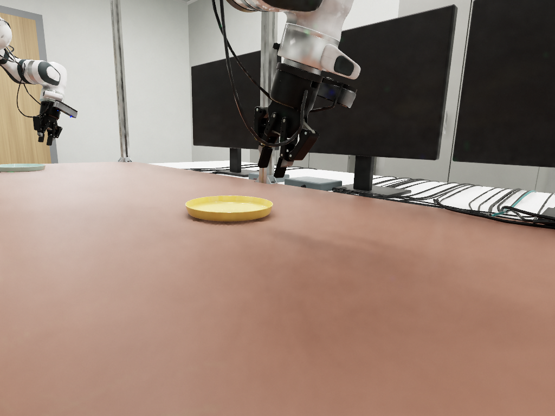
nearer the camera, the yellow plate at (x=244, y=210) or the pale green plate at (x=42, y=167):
yellow plate
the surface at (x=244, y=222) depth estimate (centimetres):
63
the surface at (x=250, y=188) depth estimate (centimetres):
105
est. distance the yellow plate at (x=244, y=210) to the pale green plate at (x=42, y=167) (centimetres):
115
